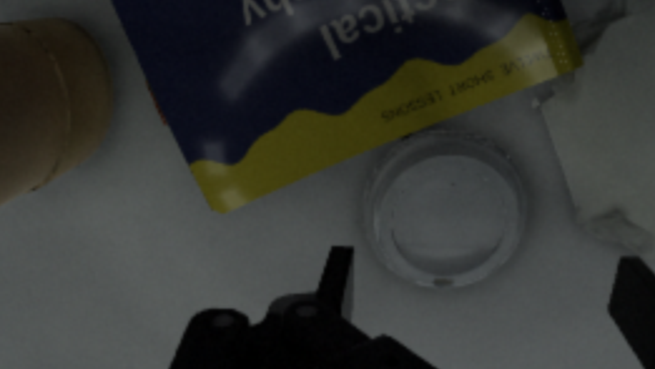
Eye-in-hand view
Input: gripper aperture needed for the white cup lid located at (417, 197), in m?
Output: 0.090 m
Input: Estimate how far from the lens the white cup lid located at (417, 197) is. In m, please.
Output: 0.262 m
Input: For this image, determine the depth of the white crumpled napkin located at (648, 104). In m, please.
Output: 0.247 m
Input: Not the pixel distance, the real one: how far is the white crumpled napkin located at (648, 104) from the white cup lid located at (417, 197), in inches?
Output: 5.2 in
